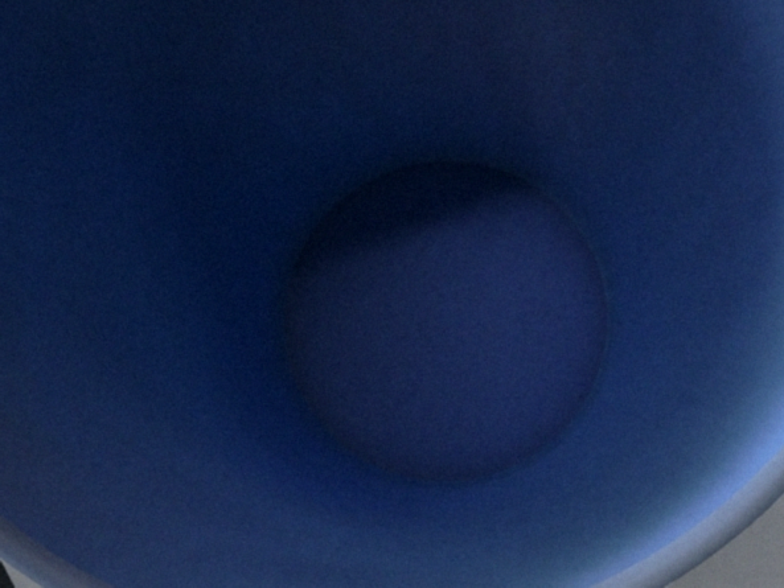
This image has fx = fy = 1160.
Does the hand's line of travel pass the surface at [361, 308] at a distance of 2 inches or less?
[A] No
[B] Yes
B
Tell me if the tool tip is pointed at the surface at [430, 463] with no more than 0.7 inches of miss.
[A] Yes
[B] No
B
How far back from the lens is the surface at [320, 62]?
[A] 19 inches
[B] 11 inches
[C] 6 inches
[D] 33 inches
C
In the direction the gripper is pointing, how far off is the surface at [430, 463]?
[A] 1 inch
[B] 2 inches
A
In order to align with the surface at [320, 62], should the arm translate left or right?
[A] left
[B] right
A
